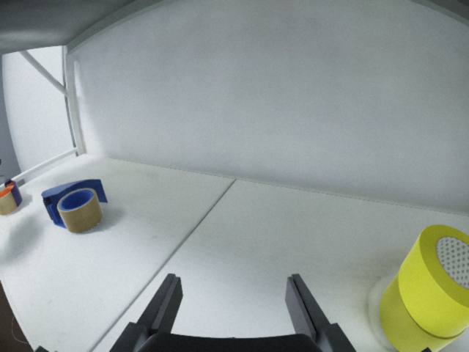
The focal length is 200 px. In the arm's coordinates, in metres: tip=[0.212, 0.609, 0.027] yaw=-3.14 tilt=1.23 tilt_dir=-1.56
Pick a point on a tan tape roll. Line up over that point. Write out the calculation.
Tan tape roll: at (80, 218)
Where the gripper would land: (235, 346)
Offset right in the image ≈ -0.263 m
Offset up in the image ≈ 0.150 m
Image right, in the arm's axes = (cos(yaw), sin(yaw)) = (cos(-3.14), sin(-3.14)) = (-1.000, -0.002)
Image up, in the arm's axes = (-sin(yaw), cos(yaw)) = (0.002, -1.000)
Move = offset right × image right + offset up × image up = -0.263 × (-1.000, -0.002) + 0.150 × (0.002, -1.000) = (0.263, -0.149) m
New position = tip + move = (0.212, 0.609) + (0.263, -0.149) = (0.475, 0.460) m
Distance to move = √(0.263² + (-0.149)²) = 0.302 m
Lined up before the move (within 0.02 m)? 0.302 ≥ 0.02, so no
